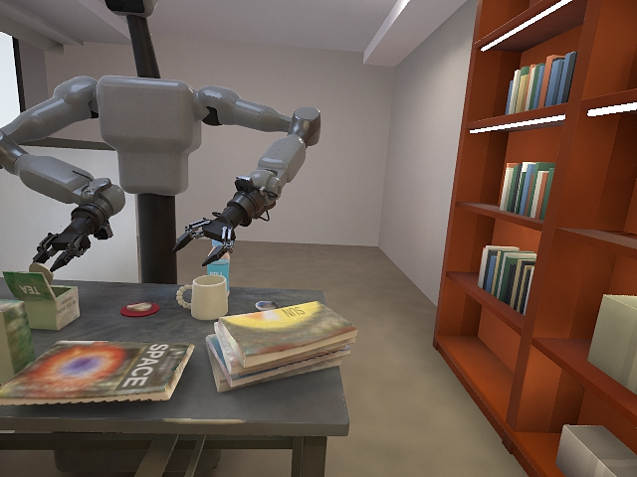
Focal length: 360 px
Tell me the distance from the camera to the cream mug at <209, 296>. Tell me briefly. That's 85.8 cm.
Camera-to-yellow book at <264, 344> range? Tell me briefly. Roughly 55.7 cm from the viewpoint.
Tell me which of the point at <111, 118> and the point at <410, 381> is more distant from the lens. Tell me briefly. I'd go with the point at <410, 381>.
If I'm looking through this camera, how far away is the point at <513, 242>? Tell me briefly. Somewhere near 196.8 cm.
